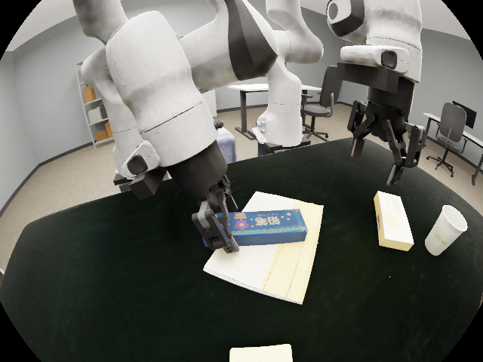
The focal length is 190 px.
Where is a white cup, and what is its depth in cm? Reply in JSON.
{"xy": [436, 238], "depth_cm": 20.3}
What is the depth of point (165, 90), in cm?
15.5
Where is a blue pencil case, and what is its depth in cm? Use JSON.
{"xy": [247, 223], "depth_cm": 29.4}
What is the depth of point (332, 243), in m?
0.287
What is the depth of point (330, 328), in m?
0.168
